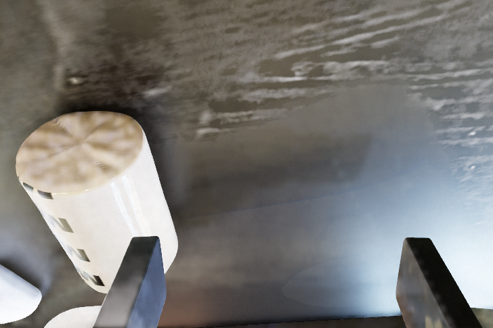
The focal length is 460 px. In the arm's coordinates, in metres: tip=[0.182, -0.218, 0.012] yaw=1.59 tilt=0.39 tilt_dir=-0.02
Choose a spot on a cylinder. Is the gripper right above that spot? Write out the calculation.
Cylinder: pixel (91, 207)
Where the gripper would land: (276, 93)
Error right in the image ≈ -0.068 m
Error up in the image ≈ -0.017 m
Image right, in the arm's axes = (cos(yaw), sin(yaw)) = (cos(1.59), sin(1.59)) = (-0.019, 1.000)
Image up, in the arm's axes = (-sin(yaw), cos(yaw)) = (-1.000, -0.019)
Move = error right × image right + error up × image up = -0.068 × (-0.019, 1.000) + (-0.017) × (-1.000, -0.019) = (0.018, -0.068) m
New position = tip + move = (0.182, -0.218) + (0.018, -0.068) = (0.200, -0.286) m
Length of the move = √(0.018² + (-0.068)²) = 0.070 m
Lined up (within 0.02 m)? 0.070 ≥ 0.02, so no
